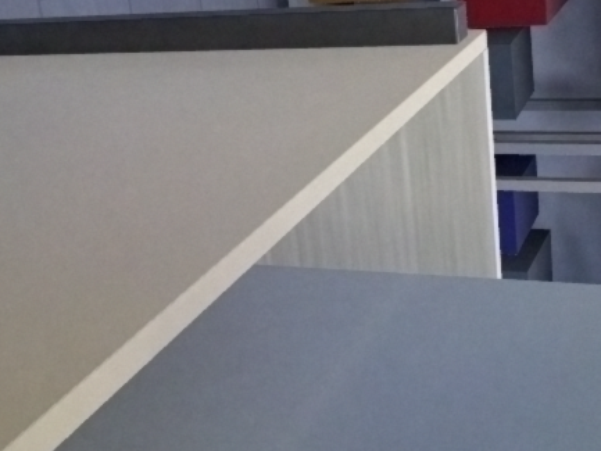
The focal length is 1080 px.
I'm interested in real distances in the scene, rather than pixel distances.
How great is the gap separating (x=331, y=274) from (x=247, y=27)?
239 mm

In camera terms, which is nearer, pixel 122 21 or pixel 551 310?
pixel 551 310

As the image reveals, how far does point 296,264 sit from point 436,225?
10.0 centimetres

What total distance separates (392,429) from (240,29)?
0.35 metres

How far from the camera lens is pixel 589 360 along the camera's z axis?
0.32 m

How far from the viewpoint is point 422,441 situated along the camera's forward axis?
0.29 metres

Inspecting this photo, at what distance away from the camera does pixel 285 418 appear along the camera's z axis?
0.31m

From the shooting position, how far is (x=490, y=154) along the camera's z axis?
1.990 feet

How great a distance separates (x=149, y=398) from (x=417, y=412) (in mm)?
84

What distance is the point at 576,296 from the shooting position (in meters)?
0.36

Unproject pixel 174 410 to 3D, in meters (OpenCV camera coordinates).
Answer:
(-0.038, 0.055, 0.325)

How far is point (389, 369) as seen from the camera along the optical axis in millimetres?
331

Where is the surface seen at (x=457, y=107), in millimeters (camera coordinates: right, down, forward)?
(88, -66, 603)

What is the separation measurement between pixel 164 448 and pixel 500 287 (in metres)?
0.14

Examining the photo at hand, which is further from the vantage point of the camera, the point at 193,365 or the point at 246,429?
the point at 193,365

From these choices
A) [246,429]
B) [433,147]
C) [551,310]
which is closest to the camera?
[246,429]

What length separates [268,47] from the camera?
602mm

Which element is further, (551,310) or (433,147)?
(433,147)

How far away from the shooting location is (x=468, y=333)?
347 millimetres

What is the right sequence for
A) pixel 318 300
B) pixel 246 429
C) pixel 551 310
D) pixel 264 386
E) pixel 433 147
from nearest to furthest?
pixel 246 429 → pixel 264 386 → pixel 551 310 → pixel 318 300 → pixel 433 147

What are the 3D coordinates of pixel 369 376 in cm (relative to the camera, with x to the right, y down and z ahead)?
(2.1, 4.6, 32.9)

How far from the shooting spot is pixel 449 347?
0.34 m

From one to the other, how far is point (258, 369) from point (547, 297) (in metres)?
0.10
